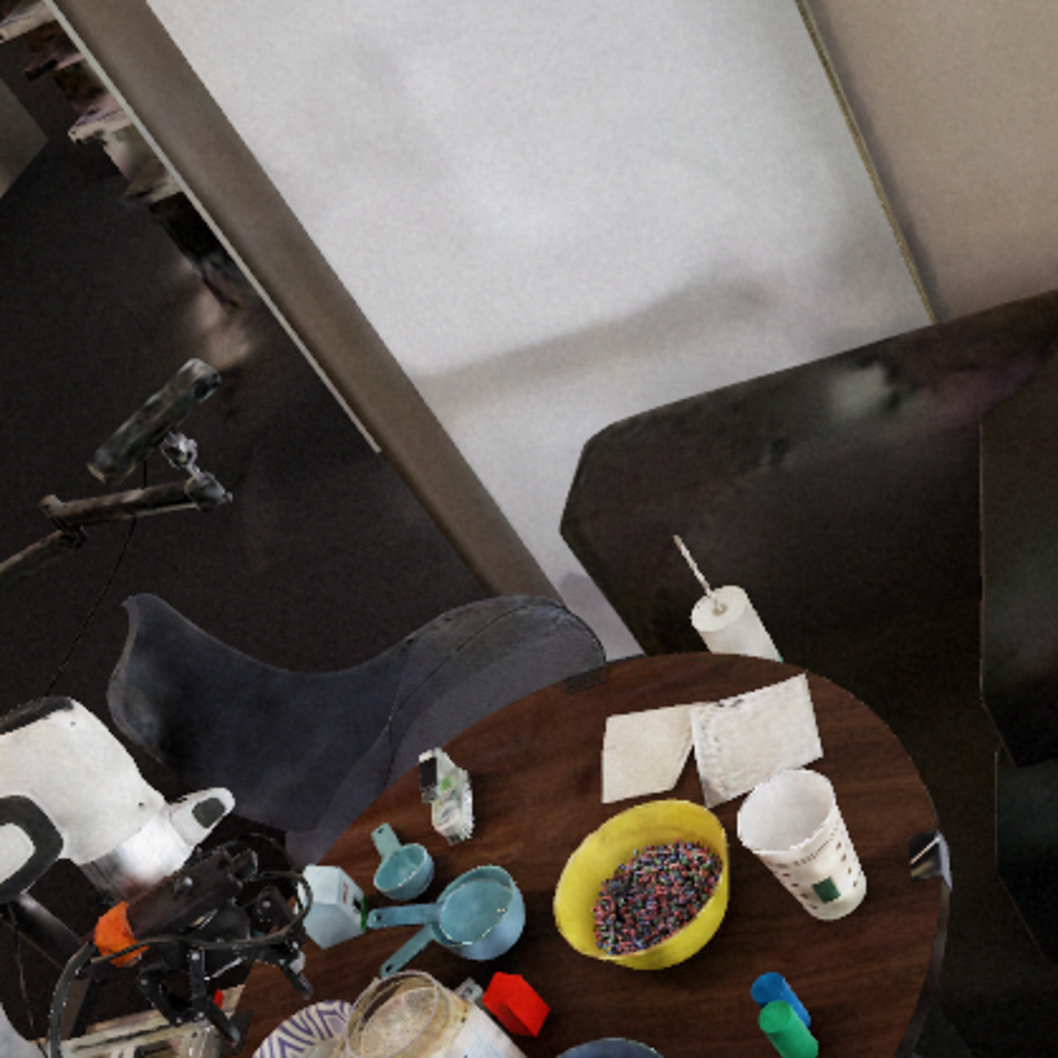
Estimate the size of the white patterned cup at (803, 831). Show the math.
Actual span: about 13.5 cm
Endpoints: (760, 785), (863, 894)
Span in the image = sqrt((863 - 760)^2 + (894 - 785)^2) = 150 px
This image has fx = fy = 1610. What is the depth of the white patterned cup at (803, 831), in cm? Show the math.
Depth = focal length * actual span / span in the image = 1610 * 13.5 / 150 = 144.9 cm
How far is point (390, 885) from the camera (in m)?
1.686
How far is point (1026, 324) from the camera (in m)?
2.507
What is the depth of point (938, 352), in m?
2.553
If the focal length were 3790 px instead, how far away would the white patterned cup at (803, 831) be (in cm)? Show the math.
Depth = focal length * actual span / span in the image = 3790 * 13.5 / 150 = 341.1 cm
